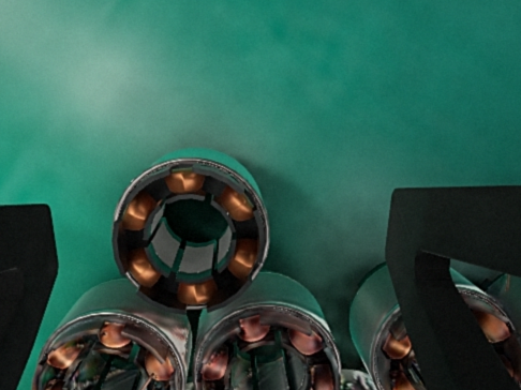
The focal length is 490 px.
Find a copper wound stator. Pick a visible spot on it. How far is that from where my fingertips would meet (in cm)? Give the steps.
Where the fingertips would meet: pixel (220, 230), depth ≈ 9.3 cm
Copper wound stator: pixel (231, 190), depth ≈ 13.3 cm
Forward = object depth - fingertip depth = 13.3 - 9.3 = 4.0 cm
Right of the fingertips ≈ 0.2 cm
Down from the fingertips ≈ -0.7 cm
Distance = √(forward² + right² + down²) = √(4.0² + 0.2² + (-0.7)²) = 4.1 cm
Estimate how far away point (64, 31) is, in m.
0.161
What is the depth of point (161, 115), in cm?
16.6
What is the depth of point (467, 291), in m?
0.142
